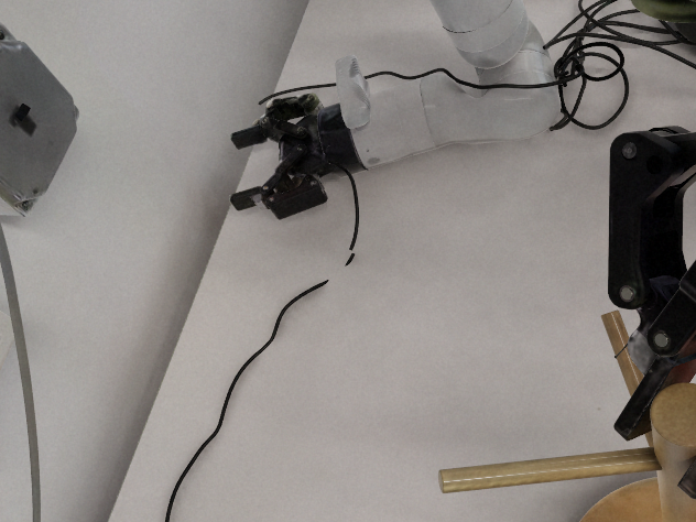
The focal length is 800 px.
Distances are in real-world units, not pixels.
The direct distance between the spot at pixel (154, 515) and the spot at pixel (310, 253) works out to 30.8cm.
Comparing how far the spot at pixel (621, 519) and the spot at pixel (432, 208) are from the camera, the farther is the spot at pixel (432, 208).
The nearer to the camera, of the spot at pixel (286, 501) and the spot at pixel (310, 253), is the spot at pixel (286, 501).
The spot at pixel (193, 336) appears at a camera distance of 84.3cm.
The camera depth at the spot at pixel (154, 515) is 74.7cm.
The distance from the spot at pixel (621, 519) to the spot at pixel (286, 501) is 28.4cm.
